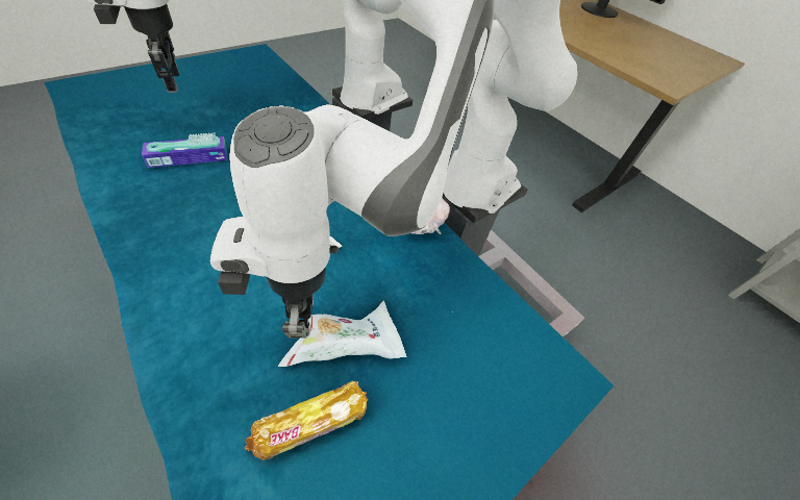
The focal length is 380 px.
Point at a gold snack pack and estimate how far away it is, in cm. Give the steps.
Pixel: (316, 424)
Edge pixels: (244, 447), (365, 394)
Apparent span = sqrt((365 - 244)^2 + (447 - 394)^2) = 132 px
Physical span: about 18.8 cm
Depth = focal length * physical span / apparent span = 380 * 18.8 / 132 = 54.1 cm
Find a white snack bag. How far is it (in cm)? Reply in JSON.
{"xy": [341, 331], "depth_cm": 64.9}
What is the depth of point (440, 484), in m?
0.577
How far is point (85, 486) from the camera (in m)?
1.094
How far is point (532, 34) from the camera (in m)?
0.623
